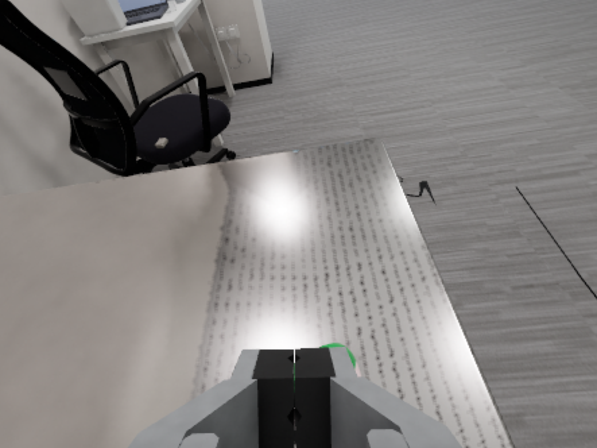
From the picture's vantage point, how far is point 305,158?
38.1 centimetres

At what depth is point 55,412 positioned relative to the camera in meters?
0.225

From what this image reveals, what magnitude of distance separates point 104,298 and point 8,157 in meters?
1.161

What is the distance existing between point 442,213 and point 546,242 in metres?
0.383

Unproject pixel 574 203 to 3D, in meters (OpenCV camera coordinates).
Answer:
(1.201, -0.094, 1.187)

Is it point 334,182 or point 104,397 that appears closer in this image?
point 104,397

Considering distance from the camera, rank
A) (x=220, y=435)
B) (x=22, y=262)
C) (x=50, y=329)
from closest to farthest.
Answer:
(x=220, y=435)
(x=50, y=329)
(x=22, y=262)

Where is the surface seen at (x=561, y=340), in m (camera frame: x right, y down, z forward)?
(0.842, 0.370, 0.885)

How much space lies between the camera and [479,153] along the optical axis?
4.808 feet

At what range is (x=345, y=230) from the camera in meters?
0.294

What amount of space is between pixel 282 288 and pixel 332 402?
0.203 metres

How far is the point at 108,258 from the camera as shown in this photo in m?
0.321

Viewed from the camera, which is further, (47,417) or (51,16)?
(51,16)

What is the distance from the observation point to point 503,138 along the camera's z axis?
1.509 m

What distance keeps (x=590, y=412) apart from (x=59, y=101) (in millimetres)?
2220

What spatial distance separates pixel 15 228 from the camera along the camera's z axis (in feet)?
1.253

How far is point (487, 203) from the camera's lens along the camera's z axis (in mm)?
1257
